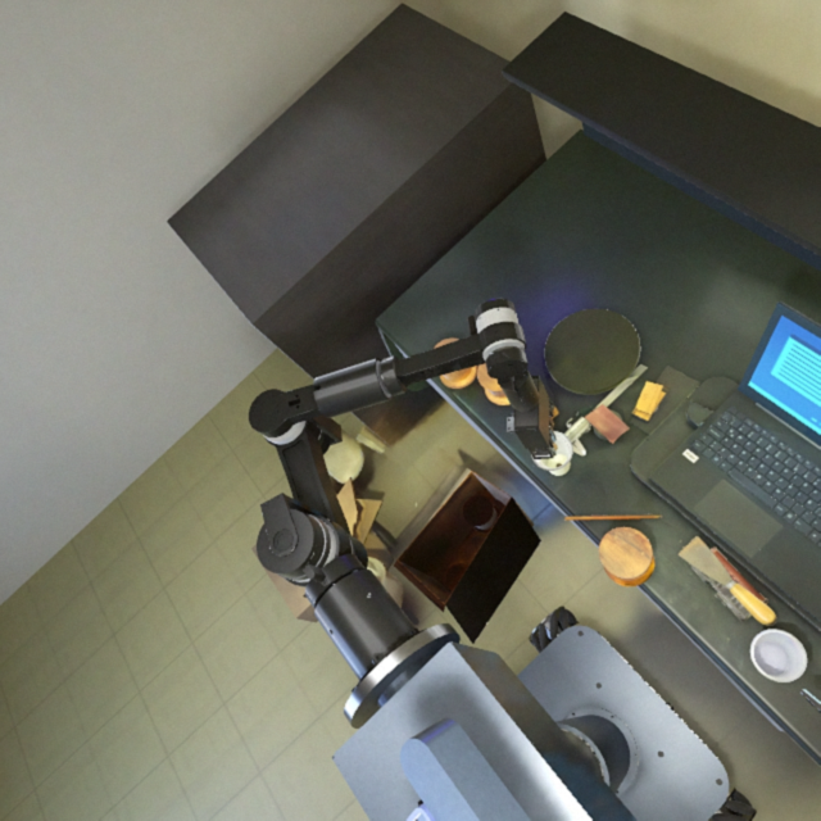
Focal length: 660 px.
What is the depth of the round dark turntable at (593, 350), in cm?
132.7
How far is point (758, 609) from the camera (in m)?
1.084
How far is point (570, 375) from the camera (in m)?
1.376
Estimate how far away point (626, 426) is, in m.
1.292
